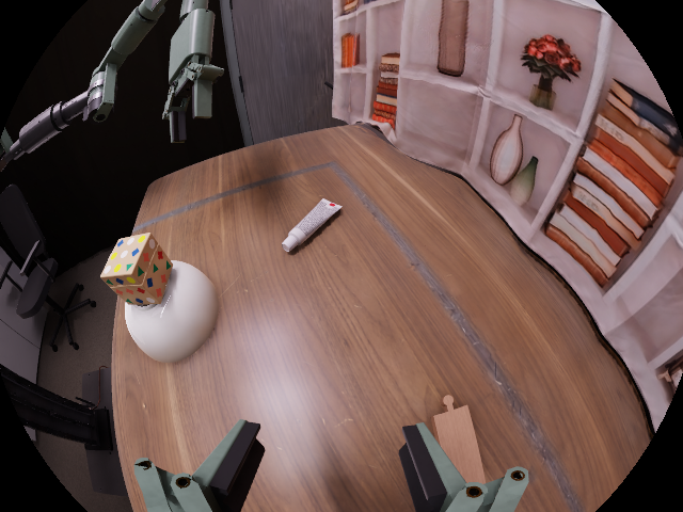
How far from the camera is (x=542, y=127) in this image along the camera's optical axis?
0.244 meters

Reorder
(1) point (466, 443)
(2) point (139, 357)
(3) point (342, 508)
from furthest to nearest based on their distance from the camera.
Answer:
(2) point (139, 357)
(1) point (466, 443)
(3) point (342, 508)

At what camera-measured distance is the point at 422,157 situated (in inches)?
19.91

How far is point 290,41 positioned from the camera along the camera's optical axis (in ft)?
4.109

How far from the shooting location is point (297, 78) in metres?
1.491

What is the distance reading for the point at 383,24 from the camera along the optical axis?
424mm

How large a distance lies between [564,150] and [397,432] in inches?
15.86

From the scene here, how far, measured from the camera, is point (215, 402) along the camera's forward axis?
0.693ft

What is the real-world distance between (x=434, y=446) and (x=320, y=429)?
0.509ft

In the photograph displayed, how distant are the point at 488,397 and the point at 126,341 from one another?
468 mm

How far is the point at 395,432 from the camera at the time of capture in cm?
19.5

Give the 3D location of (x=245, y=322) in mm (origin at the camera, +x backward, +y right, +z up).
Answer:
(-276, -115, -80)

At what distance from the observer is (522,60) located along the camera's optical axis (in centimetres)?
21.7

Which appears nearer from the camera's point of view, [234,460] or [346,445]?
[234,460]

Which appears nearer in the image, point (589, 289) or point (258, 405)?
point (258, 405)

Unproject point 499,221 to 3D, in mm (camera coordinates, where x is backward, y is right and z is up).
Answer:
(-388, 289, 63)

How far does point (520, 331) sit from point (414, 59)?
510 mm
